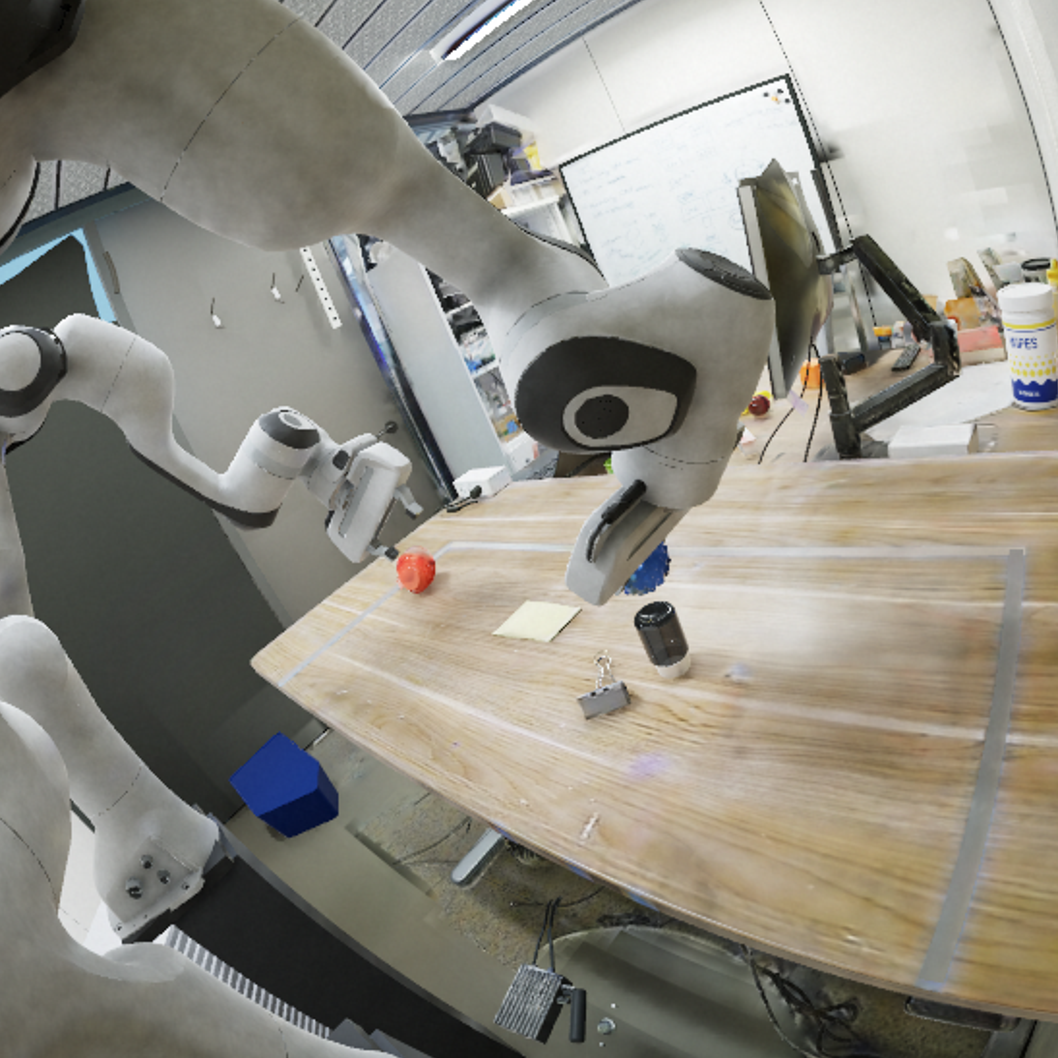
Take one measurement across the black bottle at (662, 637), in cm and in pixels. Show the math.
True size ≈ 7.1 cm
Opposite edges: (648, 603), (674, 664)
Apparent size = sqrt((674 - 648)^2 + (664 - 603)^2) = 66 px
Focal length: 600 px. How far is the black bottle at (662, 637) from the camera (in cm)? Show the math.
Depth = focal length * true size / apparent size = 600 * 7.1 / 66 = 64.5 cm
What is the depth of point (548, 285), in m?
0.365
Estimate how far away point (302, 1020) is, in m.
0.972
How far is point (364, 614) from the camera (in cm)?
110.0
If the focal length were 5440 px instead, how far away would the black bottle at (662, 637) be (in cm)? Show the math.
Depth = focal length * true size / apparent size = 5440 * 7.1 / 66 = 585.2 cm
